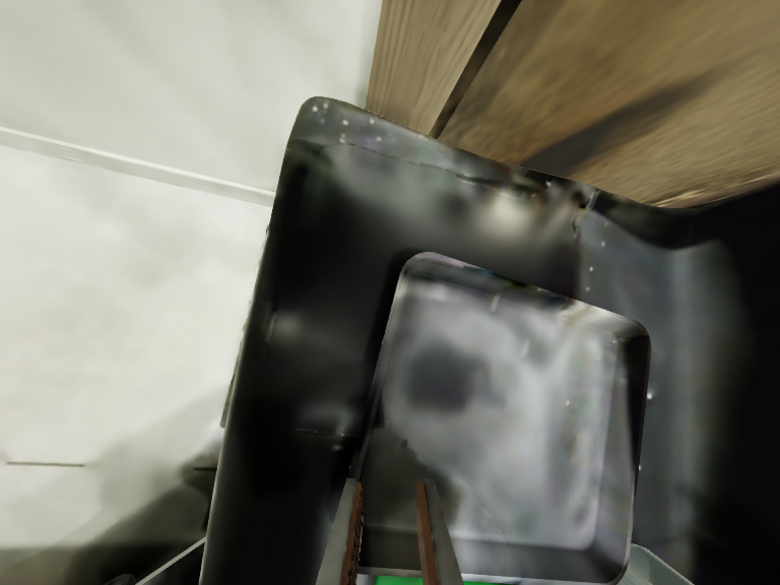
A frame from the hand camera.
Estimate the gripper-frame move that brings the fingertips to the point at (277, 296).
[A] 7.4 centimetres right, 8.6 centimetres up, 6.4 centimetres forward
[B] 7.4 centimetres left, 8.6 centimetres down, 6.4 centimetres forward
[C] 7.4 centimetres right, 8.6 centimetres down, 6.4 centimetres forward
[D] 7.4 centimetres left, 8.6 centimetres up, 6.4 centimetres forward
D
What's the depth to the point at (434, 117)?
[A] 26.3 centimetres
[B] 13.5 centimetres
A
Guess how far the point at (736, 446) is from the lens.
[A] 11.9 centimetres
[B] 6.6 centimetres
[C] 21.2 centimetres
C
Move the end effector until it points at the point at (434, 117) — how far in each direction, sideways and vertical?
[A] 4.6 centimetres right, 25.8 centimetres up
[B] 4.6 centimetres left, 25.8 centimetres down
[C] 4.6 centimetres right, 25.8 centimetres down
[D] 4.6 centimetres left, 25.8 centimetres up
A
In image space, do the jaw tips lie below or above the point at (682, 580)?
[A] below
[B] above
B
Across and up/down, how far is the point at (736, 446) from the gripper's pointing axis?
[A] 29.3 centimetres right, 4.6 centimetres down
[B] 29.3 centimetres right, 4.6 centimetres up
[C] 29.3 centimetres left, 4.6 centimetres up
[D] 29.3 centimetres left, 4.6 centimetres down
A
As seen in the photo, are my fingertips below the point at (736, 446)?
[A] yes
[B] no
A
